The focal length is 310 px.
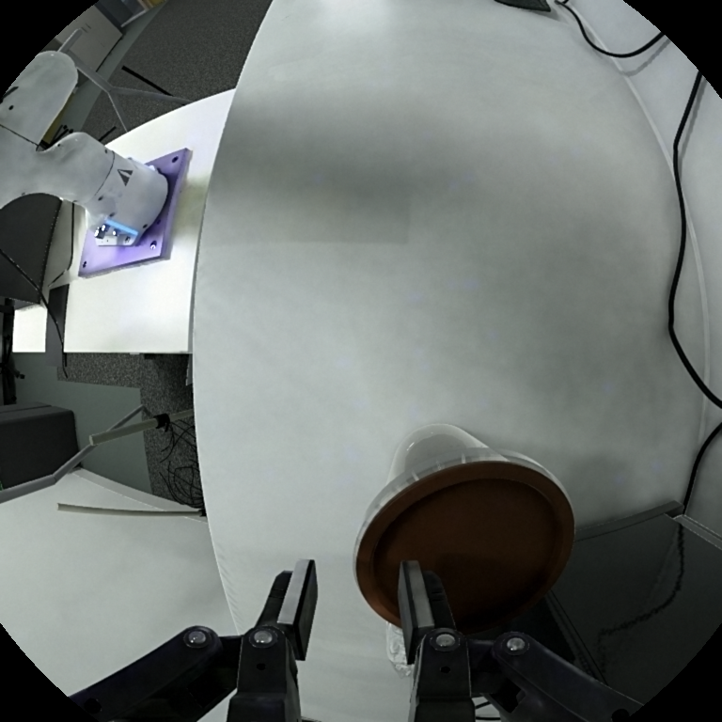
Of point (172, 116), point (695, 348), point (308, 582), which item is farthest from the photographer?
point (172, 116)

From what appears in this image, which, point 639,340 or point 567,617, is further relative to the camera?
point 639,340

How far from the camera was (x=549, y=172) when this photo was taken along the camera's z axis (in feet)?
0.72

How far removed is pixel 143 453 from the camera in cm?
128.3

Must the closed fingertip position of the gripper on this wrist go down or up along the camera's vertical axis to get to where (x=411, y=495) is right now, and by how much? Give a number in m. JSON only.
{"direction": "up", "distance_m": 0.034}

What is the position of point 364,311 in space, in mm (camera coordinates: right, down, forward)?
(3, -39, 242)

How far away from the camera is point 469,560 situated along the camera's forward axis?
10.8 centimetres

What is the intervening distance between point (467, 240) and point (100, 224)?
61.8 cm

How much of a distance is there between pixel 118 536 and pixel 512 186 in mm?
1580

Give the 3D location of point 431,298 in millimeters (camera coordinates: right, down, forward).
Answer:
(56, -50, 236)

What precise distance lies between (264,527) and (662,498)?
0.44 m

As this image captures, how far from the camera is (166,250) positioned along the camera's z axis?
46.4 cm

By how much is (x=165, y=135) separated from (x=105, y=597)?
4.274 feet

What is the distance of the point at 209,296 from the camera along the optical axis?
0.26 m

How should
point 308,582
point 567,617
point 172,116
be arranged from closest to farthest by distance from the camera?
point 308,582 → point 567,617 → point 172,116

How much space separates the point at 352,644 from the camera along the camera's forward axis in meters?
0.25

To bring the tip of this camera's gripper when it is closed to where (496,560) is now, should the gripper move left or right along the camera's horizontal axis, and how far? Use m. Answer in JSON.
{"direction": "right", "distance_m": 0.062}

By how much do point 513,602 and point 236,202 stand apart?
0.37 meters

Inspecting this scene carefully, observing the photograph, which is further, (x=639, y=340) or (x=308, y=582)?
(x=639, y=340)

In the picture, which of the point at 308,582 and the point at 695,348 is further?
the point at 695,348

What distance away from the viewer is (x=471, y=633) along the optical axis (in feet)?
0.34

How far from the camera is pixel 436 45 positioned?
22.9cm

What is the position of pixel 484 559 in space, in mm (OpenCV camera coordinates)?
(54, 87, 107)

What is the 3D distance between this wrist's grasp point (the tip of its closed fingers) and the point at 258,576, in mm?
238

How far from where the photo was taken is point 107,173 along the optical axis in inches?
12.09

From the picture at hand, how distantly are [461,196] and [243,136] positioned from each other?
238mm

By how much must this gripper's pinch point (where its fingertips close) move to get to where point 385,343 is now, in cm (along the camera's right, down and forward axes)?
(2.1, -9.8, 14.1)
